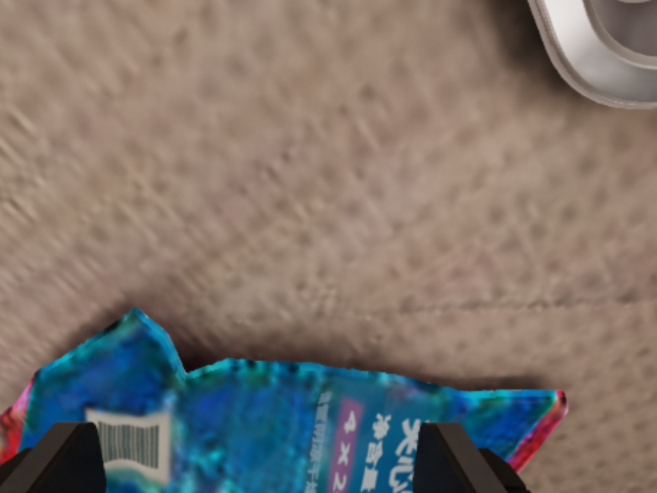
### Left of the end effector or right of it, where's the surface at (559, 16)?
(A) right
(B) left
A

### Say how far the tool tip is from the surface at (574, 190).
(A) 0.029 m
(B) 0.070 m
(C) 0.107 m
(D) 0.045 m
C

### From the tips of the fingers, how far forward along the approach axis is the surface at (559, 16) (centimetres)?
1.7 cm

